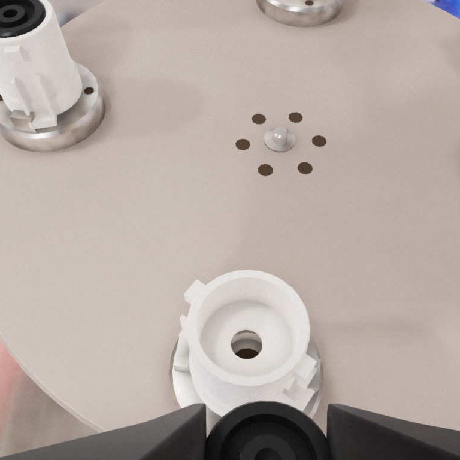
range to the white plastic cup seen at <269, 318> (inches): 6.0
Wrist-cam up/down from the tool axis toward the white plastic cup seen at <269, 318>: up
